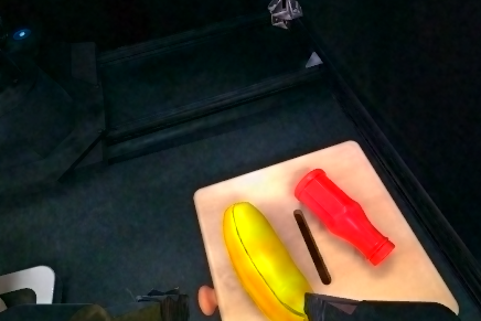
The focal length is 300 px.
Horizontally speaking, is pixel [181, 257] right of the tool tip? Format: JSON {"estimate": false}
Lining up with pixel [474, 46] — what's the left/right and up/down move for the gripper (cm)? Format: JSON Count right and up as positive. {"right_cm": 16.8, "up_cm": 16.3}
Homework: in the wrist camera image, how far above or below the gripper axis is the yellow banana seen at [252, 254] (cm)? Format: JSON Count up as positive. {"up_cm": 1.4}
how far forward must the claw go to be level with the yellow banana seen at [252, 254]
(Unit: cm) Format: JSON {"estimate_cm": 4.5}
